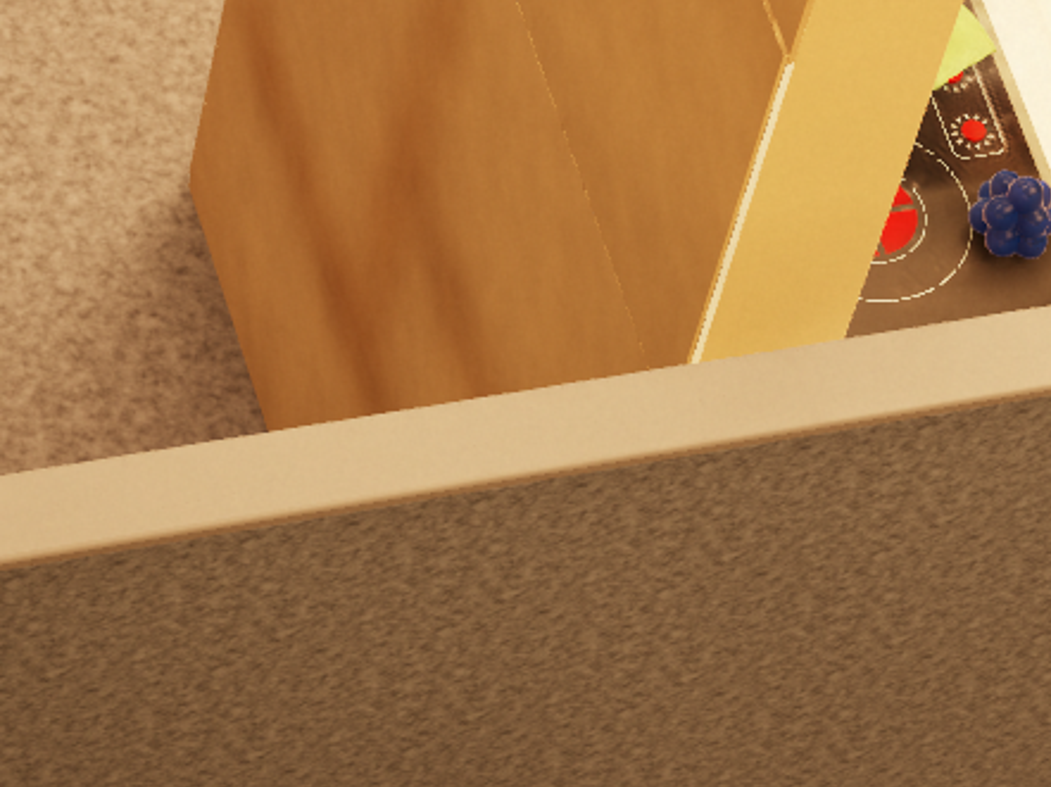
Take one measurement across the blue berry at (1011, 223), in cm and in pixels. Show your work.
Physical span ≈ 4.4 cm
Edge pixels: (997, 256), (1032, 178)
Apparent span = √((1032 − 997)² + (256 − 178)²) = 85 px
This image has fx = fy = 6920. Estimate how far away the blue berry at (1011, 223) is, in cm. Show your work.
Depth = focal length × physical span ÷ apparent span = 6920 × 4.4 ÷ 85 = 358.2 cm
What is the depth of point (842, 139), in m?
3.214
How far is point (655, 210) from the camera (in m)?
3.347
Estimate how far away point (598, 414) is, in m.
3.083
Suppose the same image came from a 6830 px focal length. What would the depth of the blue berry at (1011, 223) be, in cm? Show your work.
Depth = focal length × physical span ÷ apparent span = 6830 × 4.4 ÷ 85 = 353.6 cm
